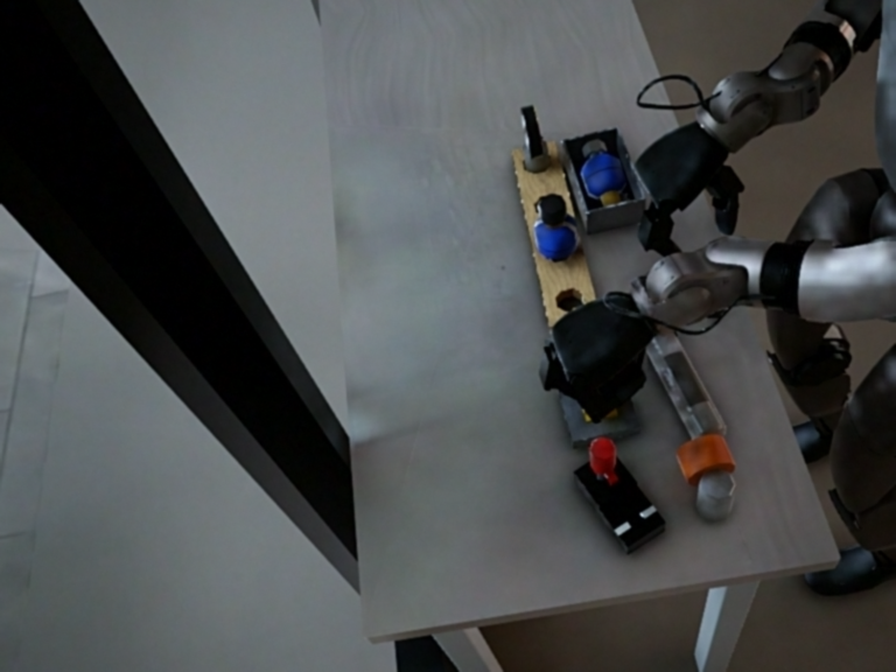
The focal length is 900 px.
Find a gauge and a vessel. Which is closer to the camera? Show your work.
Gauge: at (541, 163), depth ≈ 108.8 cm
Vessel: at (562, 237), depth ≈ 98.3 cm
Comparison: 98.3 < 108.8
Closer to the camera: vessel
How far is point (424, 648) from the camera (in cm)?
139.0
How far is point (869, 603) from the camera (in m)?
1.486
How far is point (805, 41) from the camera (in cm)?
89.4
